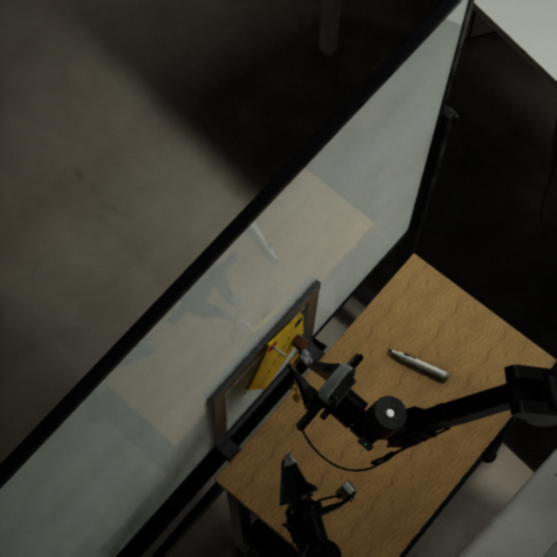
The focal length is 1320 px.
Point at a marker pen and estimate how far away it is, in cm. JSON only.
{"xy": [425, 366], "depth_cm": 260.7}
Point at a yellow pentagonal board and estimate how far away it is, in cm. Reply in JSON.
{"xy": [291, 329], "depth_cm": 238.2}
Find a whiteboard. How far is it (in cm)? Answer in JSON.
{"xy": [336, 215], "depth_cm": 220.2}
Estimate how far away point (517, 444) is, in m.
3.298
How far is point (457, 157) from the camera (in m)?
3.606
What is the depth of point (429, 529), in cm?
321.7
